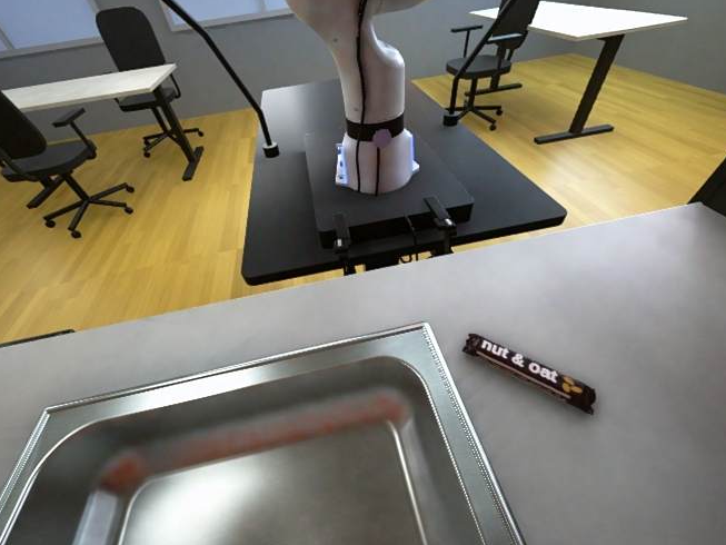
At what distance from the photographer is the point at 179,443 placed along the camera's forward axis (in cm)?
39.8

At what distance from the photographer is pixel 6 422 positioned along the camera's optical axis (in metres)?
0.344

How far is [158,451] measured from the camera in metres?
0.395

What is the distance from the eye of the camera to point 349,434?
41.3cm

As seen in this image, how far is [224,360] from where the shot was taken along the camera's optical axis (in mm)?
381

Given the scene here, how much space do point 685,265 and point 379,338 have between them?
0.442 metres

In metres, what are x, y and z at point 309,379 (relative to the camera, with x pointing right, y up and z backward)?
(-0.067, -0.132, -0.371)

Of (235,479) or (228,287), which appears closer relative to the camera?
(235,479)

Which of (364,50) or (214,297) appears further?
(214,297)

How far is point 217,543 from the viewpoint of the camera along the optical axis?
13.66 inches

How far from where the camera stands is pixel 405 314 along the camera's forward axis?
41.2 centimetres

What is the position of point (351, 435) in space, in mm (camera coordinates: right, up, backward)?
(-17, -220, -412)

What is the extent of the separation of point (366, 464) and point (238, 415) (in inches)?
7.01

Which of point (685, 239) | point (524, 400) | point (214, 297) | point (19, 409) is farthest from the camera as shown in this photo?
point (214, 297)

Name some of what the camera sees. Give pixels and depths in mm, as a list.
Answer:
- dark wrapped candy bar (573,388): 317 mm

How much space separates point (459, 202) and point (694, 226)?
1.148ft

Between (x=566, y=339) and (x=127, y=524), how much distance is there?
1.892 ft

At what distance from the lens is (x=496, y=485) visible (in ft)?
0.918
